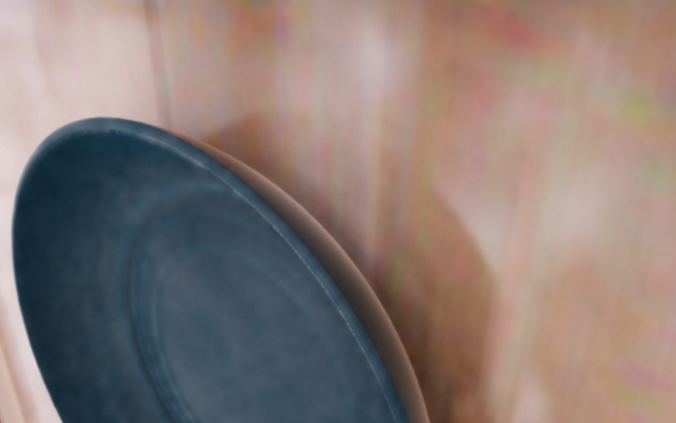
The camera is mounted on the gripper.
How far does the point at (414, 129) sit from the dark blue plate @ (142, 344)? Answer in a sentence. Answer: From the dark blue plate @ (142, 344) to the point at (414, 129) it is 17.1 centimeters.
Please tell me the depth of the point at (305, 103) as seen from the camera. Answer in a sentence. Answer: The camera sees the point at (305, 103) at a depth of 13.5 centimeters.
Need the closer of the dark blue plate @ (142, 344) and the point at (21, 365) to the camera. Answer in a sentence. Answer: Between the dark blue plate @ (142, 344) and the point at (21, 365), the lens is nearest to the dark blue plate @ (142, 344).
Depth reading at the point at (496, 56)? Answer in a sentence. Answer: From the viewpoint of this photo, the point at (496, 56) is 9.7 centimeters away.
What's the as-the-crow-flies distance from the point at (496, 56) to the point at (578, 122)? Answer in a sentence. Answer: The actual distance between the point at (496, 56) and the point at (578, 122) is close to 2.3 centimeters.
